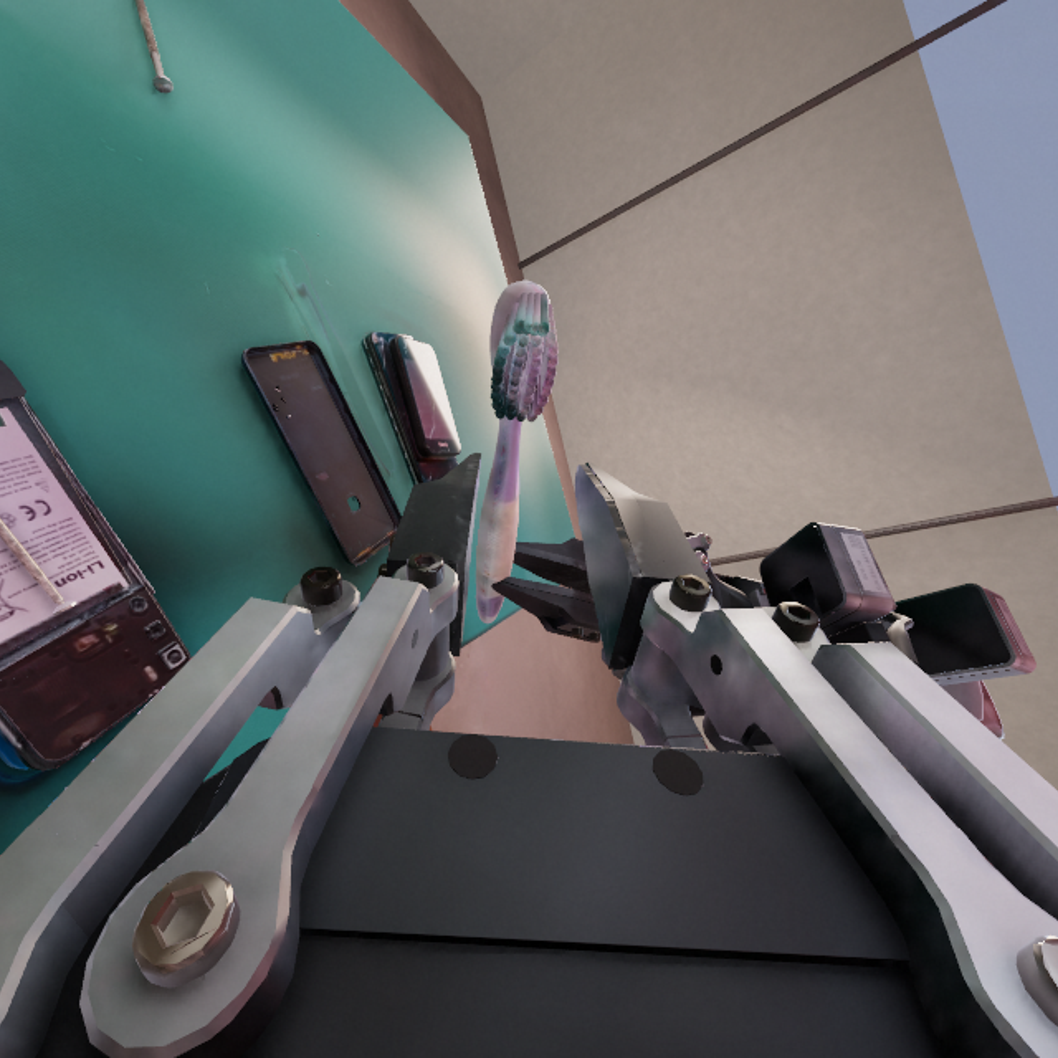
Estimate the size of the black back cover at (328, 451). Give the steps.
Physical size ≈ 17.4 cm
Edges: (274, 344), (378, 551)
Size in the image = √((378 − 274)² + (551 − 344)²) = 232 px
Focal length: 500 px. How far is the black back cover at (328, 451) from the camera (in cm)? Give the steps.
Distance = focal length × physical size / size in the image = 500 × 17.4 / 232 = 37.5 cm
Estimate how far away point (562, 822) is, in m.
0.041
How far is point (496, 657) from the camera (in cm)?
198.9
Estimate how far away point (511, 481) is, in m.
0.156
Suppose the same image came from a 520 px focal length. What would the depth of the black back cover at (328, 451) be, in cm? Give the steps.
Distance = focal length × physical size / size in the image = 520 × 17.4 / 232 = 39.0 cm
